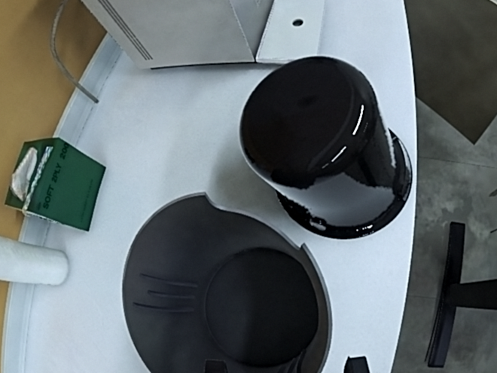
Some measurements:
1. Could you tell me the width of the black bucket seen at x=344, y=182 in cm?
around 11.3cm
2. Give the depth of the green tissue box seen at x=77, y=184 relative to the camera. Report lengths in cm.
around 40.1cm
